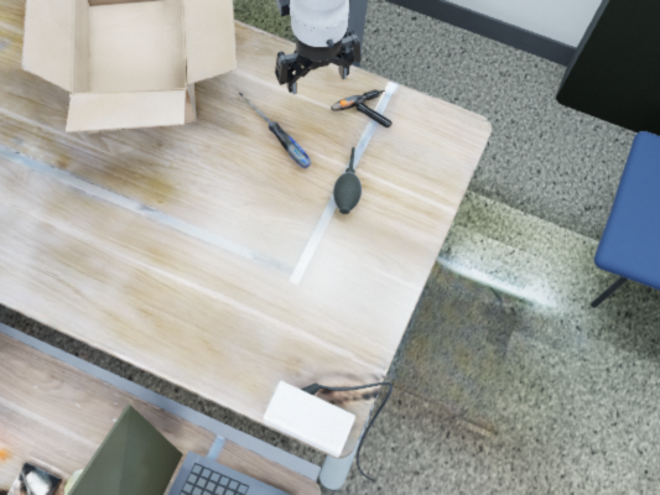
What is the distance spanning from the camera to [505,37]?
267.2 cm

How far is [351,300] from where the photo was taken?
142.1 cm

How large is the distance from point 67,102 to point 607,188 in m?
1.707

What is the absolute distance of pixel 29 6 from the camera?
1.378 m

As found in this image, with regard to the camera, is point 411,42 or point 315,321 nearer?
point 315,321

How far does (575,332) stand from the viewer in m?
2.322

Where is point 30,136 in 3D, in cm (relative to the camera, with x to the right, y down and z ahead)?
(-58.9, -21.8, 152.4)

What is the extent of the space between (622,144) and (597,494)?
112.4 centimetres

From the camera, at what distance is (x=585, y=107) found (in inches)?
101.49

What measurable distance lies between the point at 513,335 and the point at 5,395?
143.2 cm

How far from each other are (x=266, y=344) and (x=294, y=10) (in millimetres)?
575

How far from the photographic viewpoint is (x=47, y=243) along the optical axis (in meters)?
1.442

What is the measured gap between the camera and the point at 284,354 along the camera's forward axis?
1.379 metres

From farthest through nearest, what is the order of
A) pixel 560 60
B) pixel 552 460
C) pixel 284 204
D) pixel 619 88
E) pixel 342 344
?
pixel 560 60 > pixel 619 88 > pixel 552 460 > pixel 284 204 > pixel 342 344

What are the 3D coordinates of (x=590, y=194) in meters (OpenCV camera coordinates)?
(0.830, -0.168, 2.495)

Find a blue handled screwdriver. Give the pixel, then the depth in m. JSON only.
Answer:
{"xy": [292, 146], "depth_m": 1.506}

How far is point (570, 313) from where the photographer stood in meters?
2.344

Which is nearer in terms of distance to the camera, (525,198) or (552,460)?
(552,460)

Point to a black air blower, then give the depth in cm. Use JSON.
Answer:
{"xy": [349, 197], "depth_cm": 144.3}
